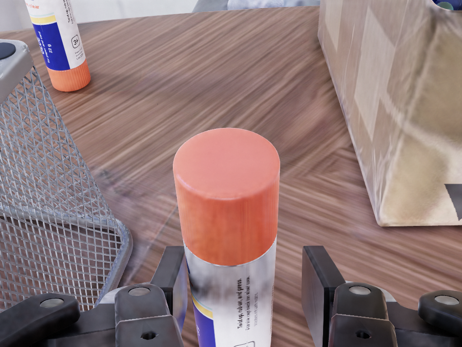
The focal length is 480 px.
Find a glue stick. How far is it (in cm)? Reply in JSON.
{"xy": [233, 299], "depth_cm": 13.7}
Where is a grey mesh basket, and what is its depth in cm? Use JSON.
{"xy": [14, 55], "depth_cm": 15.1}
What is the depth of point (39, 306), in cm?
10.8
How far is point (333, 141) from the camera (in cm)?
28.6
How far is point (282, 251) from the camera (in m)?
0.228
